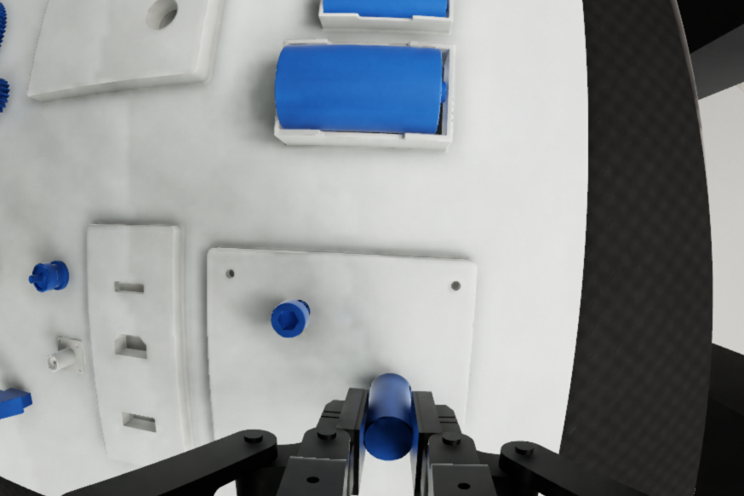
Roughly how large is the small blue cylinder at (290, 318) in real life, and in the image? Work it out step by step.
Physical span ≈ 1.4 cm
Edges: (290, 300), (290, 338)
Span in the image = 338 - 300 = 38 px
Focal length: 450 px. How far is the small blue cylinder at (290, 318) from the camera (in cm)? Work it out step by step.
Depth = focal length * physical span / span in the image = 450 * 1.4 / 38 = 16.6 cm
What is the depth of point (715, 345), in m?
0.531
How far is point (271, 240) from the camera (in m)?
0.178
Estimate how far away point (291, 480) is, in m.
0.077
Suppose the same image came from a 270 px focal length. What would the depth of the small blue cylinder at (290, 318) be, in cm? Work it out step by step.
Depth = focal length * physical span / span in the image = 270 * 1.4 / 38 = 9.9 cm
